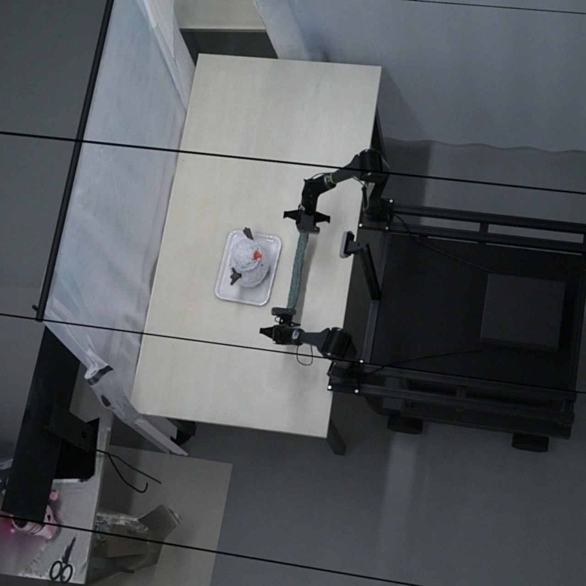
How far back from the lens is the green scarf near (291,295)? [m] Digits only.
4.20

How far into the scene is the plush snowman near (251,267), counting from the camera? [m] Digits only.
4.20

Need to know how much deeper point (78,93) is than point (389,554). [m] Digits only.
0.83

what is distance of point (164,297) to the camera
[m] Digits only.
4.36

